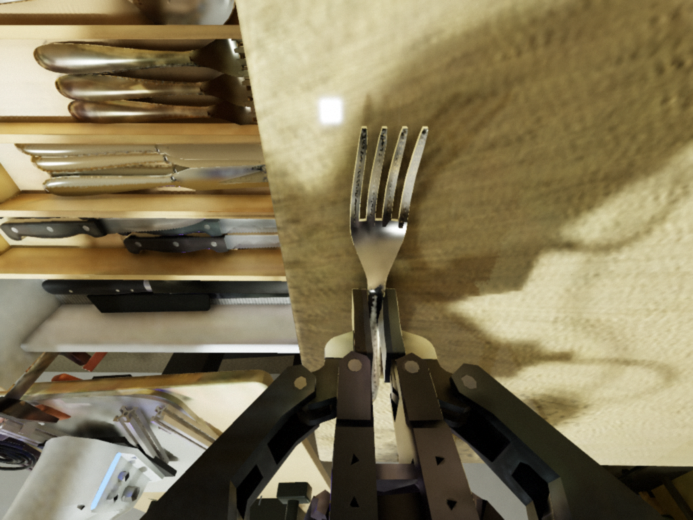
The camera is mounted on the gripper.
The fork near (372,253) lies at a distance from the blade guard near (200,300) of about 30 centimetres.
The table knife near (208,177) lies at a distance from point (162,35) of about 10 centimetres.
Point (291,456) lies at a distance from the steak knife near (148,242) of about 57 centimetres.
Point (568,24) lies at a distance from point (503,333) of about 14 centimetres.
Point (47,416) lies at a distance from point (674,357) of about 79 centimetres.
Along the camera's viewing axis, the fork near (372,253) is 13 centimetres out.
